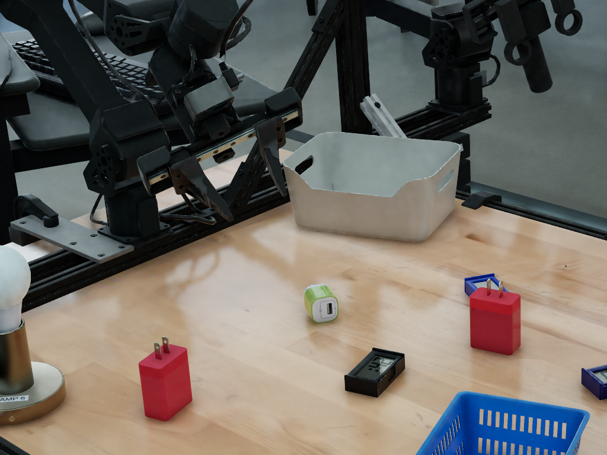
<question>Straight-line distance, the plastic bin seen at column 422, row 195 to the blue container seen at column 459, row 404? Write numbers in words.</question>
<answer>Forty-six centimetres.</answer>
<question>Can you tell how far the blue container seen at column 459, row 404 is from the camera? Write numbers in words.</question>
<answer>One hundred twelve centimetres.</answer>
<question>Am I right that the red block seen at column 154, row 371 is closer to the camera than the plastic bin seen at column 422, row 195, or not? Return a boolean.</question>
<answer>True</answer>
